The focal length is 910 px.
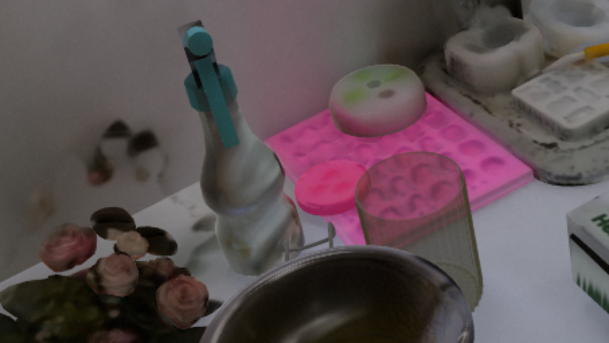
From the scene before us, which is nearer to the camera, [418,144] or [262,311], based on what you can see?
[262,311]

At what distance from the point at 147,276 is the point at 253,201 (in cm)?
7.8

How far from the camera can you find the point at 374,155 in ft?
2.222

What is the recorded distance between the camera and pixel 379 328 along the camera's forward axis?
44.0 cm

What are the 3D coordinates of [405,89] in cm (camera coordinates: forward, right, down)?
(69.5, 7.8, -6.3)

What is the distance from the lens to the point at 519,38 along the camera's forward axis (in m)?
0.701

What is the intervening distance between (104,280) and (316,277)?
0.148 meters

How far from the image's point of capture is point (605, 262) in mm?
468

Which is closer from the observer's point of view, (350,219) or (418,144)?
(350,219)

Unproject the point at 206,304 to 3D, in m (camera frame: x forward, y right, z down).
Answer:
(0.541, -0.056, 0.077)

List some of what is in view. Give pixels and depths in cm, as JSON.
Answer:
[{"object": "white silicone mold", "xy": [567, 90], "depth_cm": 65.5}, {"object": "small pink mold", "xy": [324, 198], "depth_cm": 63.7}]

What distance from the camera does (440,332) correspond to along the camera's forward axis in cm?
40.9

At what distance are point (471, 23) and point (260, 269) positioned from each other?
27.7 cm

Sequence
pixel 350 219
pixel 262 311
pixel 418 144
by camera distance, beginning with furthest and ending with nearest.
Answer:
pixel 418 144, pixel 350 219, pixel 262 311

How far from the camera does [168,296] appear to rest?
53.4cm

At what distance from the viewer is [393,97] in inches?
27.14

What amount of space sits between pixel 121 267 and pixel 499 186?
0.253 m

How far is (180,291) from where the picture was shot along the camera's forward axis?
0.537m
